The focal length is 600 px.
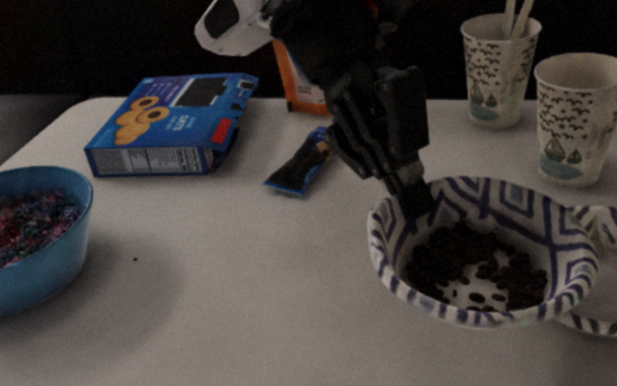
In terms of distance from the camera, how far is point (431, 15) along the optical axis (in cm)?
126.7

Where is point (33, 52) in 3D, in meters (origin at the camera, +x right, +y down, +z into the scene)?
(-0.699, -0.357, 1.539)

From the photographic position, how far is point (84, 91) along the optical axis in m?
1.555

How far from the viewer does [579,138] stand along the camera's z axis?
0.560m

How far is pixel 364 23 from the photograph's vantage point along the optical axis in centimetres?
42.3

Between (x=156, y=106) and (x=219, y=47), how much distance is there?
1.094ft

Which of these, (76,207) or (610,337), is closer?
(610,337)

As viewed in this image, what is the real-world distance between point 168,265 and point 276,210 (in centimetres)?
12.4

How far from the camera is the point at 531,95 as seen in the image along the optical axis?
4.219 ft

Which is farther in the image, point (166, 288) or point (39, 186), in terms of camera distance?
point (39, 186)

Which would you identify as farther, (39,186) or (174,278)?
(39,186)

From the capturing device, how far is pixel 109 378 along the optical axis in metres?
0.469

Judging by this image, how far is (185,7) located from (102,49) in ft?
0.839

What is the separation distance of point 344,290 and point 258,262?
9.2 centimetres

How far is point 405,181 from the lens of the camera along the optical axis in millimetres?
428

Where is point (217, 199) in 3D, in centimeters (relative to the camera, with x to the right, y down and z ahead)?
(-10.0, 0.7, 65.8)

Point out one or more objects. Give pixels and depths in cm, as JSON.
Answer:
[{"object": "blue snack wrapper", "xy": [312, 157], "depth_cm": 67.5}, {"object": "paper cup", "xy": [594, 112], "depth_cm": 54.1}, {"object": "blue bowl", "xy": [2, 299], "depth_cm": 51.9}, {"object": "patterned paper bowl", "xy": [462, 196], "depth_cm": 45.0}, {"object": "blue snack box", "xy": [173, 111], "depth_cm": 75.2}]

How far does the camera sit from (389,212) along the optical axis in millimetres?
427
